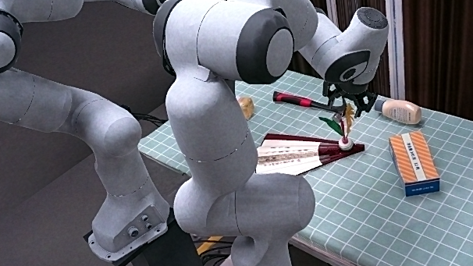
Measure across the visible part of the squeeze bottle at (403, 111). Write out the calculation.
Physical span ≈ 12.4 cm
Edge pixels: (382, 104), (421, 117)
Span in pixels = sqrt((421 - 382)^2 + (117 - 104)^2) = 41 px
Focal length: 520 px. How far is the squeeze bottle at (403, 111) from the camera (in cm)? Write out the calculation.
Distance from the camera = focal length * physical span / span in pixels = 520 * 12.4 / 41 = 157.3 cm
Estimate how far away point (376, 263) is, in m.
1.208
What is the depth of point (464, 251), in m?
1.200
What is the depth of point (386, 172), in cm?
144.5
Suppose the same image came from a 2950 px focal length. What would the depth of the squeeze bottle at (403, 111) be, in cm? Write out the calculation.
Distance from the camera = focal length * physical span / span in pixels = 2950 * 12.4 / 41 = 892.2 cm
